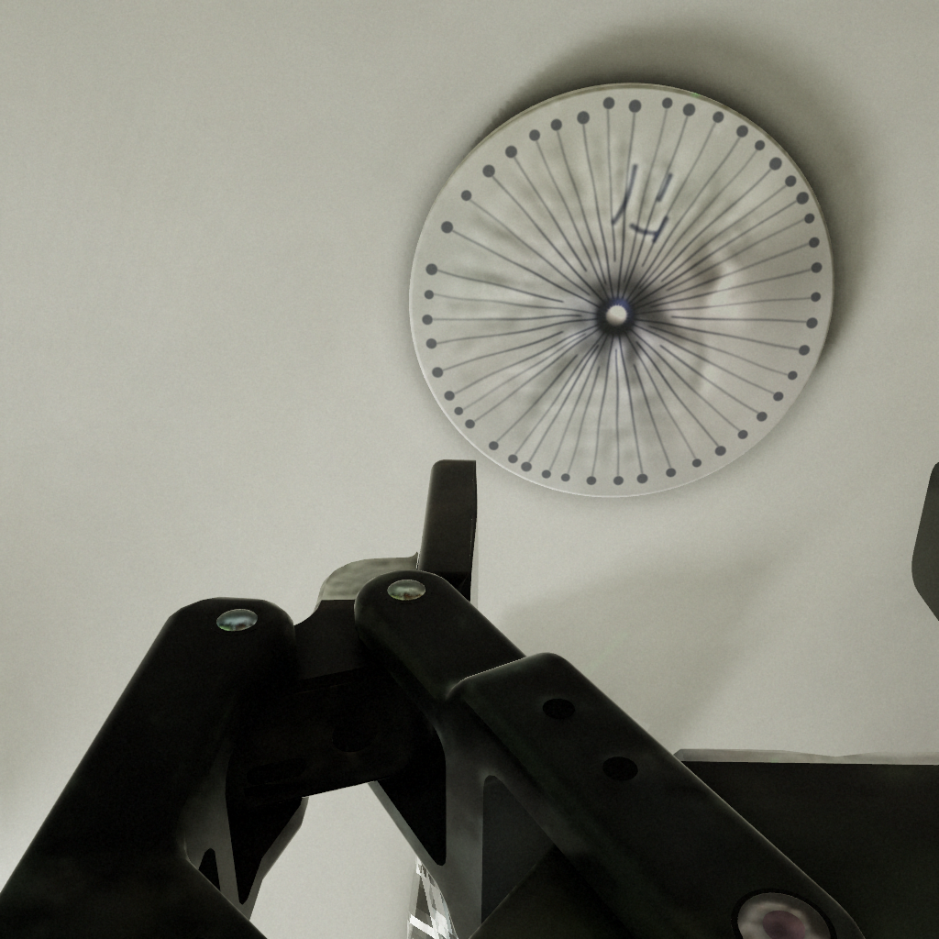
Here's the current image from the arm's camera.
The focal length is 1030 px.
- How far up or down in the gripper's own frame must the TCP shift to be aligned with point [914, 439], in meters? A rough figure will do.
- 0.03 m down.
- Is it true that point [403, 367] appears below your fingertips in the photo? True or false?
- False.
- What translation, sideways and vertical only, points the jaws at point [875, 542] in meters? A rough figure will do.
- 0.07 m right, 0.06 m down.
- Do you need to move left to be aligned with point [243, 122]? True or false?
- True.
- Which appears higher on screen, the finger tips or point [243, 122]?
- Point [243, 122].
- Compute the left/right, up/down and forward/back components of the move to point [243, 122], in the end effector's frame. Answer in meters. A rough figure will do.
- 0.09 m left, 0.05 m up, 0.10 m forward.
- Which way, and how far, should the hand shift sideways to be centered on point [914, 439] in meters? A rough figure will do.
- 0.08 m right.
